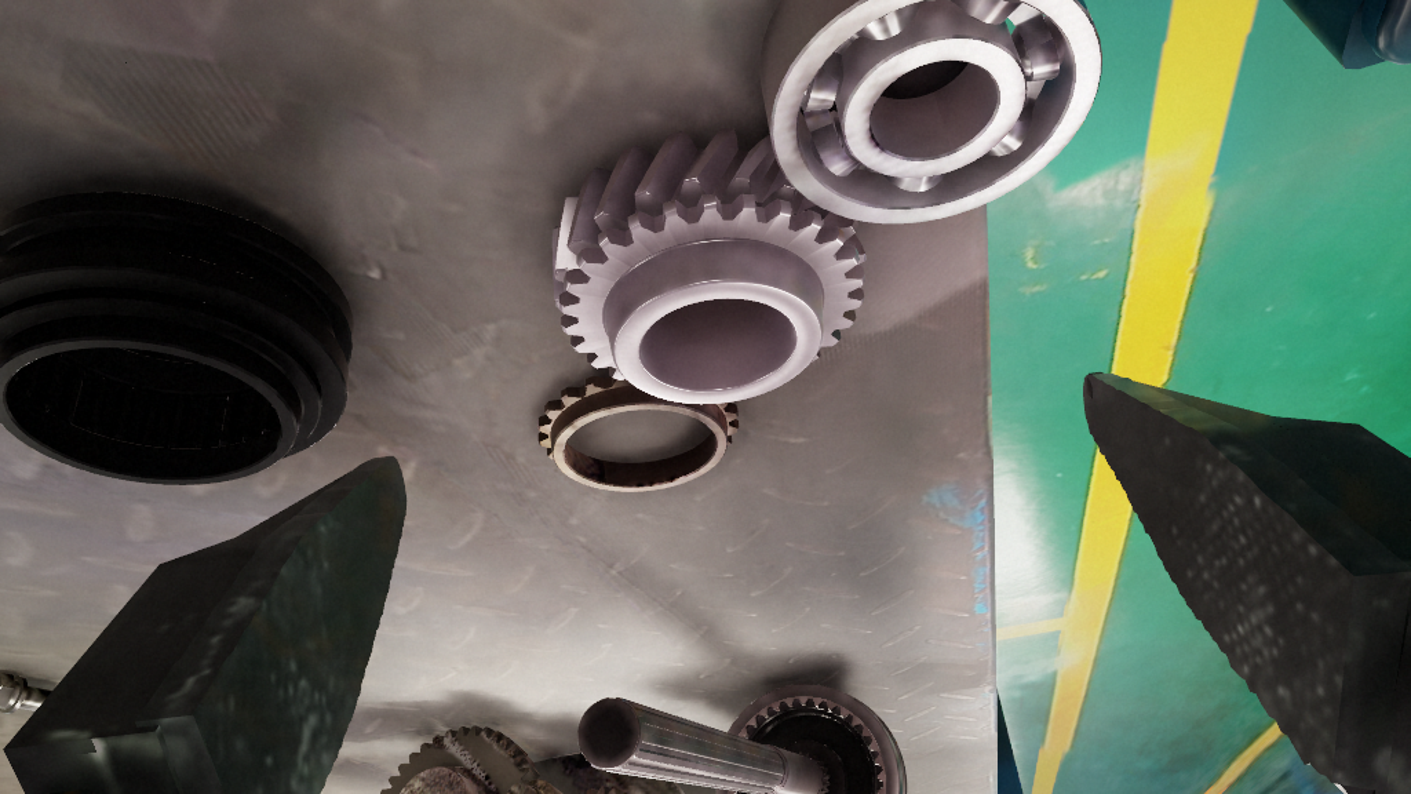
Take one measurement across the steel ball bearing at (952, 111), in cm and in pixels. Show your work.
Real span ≈ 5.3 cm
Opposite edges: (766, 111), (1089, 111)
Span in pixels = 1089 - 766 = 323 px
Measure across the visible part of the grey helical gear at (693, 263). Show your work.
Real span ≈ 5.4 cm
Opposite edges: (597, 166), (801, 371)
Span in pixels = sqrt((801 - 597)^2 + (371 - 166)^2) = 289 px
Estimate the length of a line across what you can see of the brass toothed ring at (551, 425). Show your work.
Real span ≈ 4.7 cm
Opposite edges: (538, 417), (721, 458)
Span in pixels = sqrt((721 - 538)^2 + (458 - 417)^2) = 188 px
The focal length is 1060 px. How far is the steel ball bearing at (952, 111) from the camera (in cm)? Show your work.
Distance = focal length * real span / span in pixels = 1060 * 5.3 / 323 = 17.4 cm
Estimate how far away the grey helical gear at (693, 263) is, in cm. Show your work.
Distance = focal length * real span / span in pixels = 1060 * 5.4 / 289 = 19.8 cm
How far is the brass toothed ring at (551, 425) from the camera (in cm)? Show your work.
Distance = focal length * real span / span in pixels = 1060 * 4.7 / 188 = 26.5 cm
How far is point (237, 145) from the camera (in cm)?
17.9
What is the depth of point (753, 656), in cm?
42.6
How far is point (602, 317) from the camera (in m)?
0.197
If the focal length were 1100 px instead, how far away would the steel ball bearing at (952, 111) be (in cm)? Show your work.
Distance = focal length * real span / span in pixels = 1100 * 5.3 / 323 = 18.0 cm
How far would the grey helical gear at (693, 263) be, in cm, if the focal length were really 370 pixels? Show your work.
Distance = focal length * real span / span in pixels = 370 * 5.4 / 289 = 6.9 cm
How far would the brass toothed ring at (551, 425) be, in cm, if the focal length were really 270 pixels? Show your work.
Distance = focal length * real span / span in pixels = 270 * 4.7 / 188 = 6.8 cm
